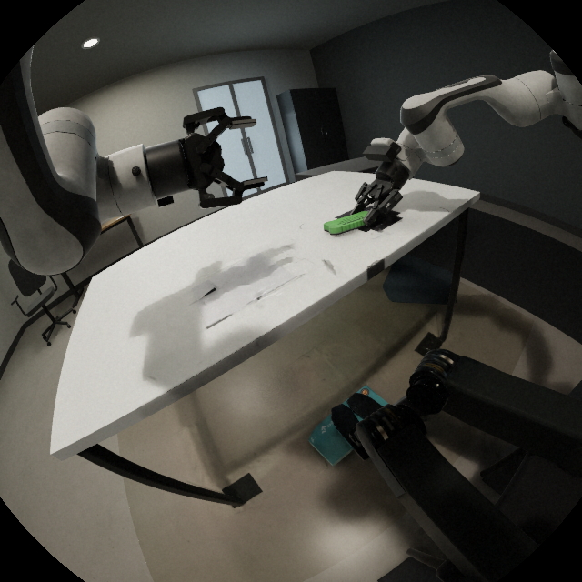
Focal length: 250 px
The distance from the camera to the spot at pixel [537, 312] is 0.950 metres.
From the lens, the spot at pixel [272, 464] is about 0.789 metres away.
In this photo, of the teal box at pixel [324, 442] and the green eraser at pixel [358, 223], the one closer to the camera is the green eraser.
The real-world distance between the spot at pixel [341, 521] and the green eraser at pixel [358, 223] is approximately 0.931 metres.
